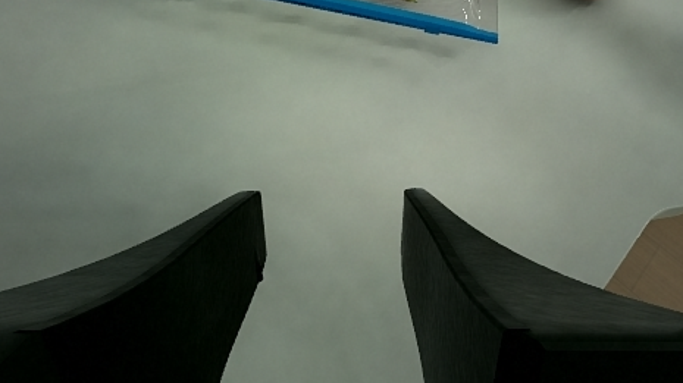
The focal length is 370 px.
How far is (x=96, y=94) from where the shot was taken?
26.2cm

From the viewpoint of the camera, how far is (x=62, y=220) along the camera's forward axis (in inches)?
8.69

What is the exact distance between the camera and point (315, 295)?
208mm

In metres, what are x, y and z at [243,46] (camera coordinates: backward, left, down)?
(-0.290, 0.076, -0.115)

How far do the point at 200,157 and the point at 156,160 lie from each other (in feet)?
0.086

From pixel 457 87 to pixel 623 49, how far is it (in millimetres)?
171

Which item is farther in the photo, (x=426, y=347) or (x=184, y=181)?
(x=184, y=181)

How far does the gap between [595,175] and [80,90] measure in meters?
0.361

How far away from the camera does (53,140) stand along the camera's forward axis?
0.244m

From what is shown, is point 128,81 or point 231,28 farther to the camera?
point 231,28

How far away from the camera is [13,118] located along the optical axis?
0.250m

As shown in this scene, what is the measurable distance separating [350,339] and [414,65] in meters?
0.207

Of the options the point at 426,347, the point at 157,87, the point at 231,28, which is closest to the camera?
the point at 426,347

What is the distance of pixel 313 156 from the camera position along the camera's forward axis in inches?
9.74

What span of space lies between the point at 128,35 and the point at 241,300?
28.1 cm

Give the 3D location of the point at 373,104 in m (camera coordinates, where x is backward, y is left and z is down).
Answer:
(-0.269, -0.025, -0.064)

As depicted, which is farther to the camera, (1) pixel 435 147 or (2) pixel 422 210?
(1) pixel 435 147

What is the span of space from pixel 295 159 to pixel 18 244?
0.155 m

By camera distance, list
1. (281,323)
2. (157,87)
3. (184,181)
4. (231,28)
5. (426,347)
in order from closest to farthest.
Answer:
(426,347), (281,323), (184,181), (157,87), (231,28)

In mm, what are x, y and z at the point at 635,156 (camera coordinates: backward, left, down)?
(-260, -215, -26)

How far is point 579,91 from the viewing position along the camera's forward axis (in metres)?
0.286

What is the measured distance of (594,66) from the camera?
30.0 cm

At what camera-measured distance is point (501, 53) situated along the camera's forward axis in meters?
0.301
